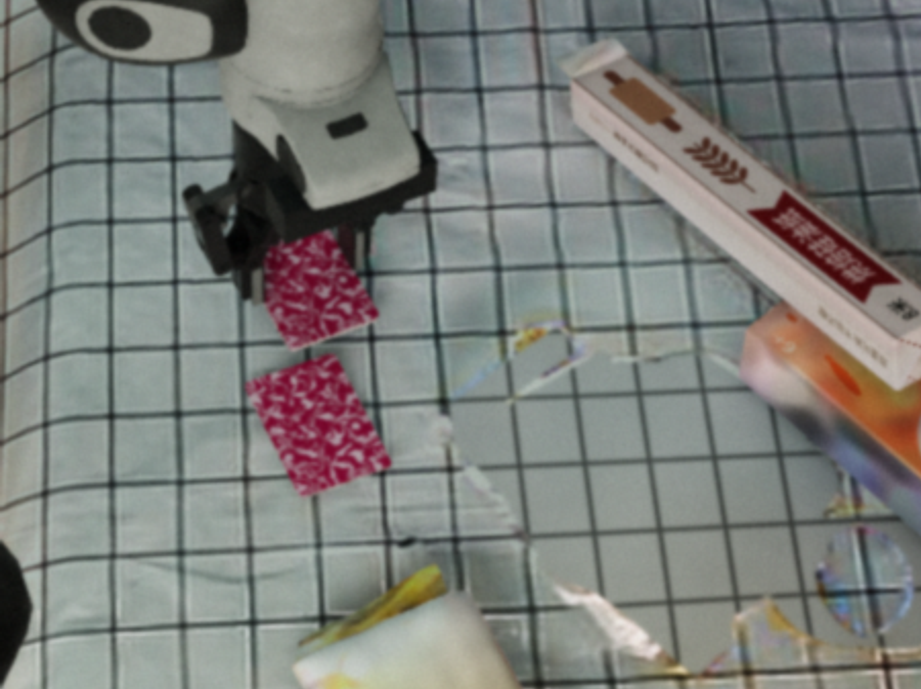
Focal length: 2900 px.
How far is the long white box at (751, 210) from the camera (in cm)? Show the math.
Real size ≈ 5.4 cm
Edges: (721, 247), (779, 176)
Size in the image = √((779 - 721)² + (247 - 176)²) = 92 px
Distance = focal length · real size / size in the image = 2900 · 5.4 / 92 = 170.2 cm
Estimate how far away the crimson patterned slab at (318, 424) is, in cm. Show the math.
Real size ≈ 5.7 cm
Edges: (274, 447), (360, 404)
Size in the image = √((360 - 274)² + (447 - 404)²) = 96 px
Distance = focal length · real size / size in the image = 2900 · 5.7 / 96 = 172.2 cm
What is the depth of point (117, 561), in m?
1.632
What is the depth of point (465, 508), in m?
1.660
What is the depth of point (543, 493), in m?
1.667
